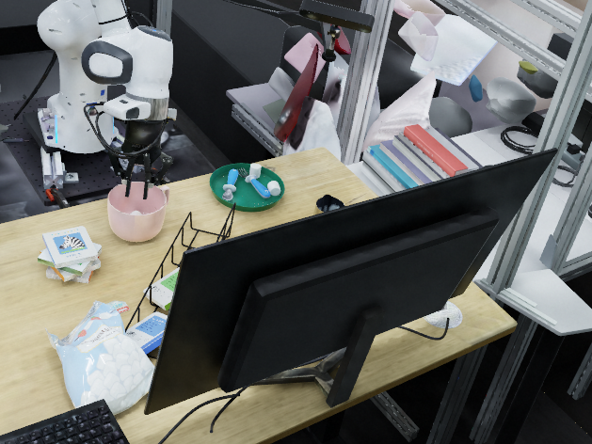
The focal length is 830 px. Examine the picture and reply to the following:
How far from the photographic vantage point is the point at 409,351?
67.16 inches

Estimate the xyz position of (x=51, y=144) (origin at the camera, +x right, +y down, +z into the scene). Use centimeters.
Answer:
(-59.7, -19.0, 204.6)

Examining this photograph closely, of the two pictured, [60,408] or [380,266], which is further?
[60,408]

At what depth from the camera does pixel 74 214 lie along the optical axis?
1.899m

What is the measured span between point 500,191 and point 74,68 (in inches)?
40.32

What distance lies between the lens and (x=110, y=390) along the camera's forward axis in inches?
57.26

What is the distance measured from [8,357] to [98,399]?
0.221 m

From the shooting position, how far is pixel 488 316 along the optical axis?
5.988ft

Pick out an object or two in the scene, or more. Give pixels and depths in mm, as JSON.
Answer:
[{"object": "teal book", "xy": [380, 157], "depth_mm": 2206}, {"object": "blue plastic bag", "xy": [92, 372], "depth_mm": 1456}, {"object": "monitor", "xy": [379, 255], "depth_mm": 1312}]

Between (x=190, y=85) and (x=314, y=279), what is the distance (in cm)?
253.0

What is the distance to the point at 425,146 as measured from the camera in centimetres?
212.7

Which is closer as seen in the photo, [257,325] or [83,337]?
[257,325]

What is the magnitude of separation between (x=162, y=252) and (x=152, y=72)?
404 millimetres

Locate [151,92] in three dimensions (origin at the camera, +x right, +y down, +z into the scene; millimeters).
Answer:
(-292, -261, 1683)

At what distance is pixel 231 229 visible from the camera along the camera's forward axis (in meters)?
1.892

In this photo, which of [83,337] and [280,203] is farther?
[280,203]

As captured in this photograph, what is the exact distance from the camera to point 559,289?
200.2 cm

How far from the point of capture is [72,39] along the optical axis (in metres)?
1.814
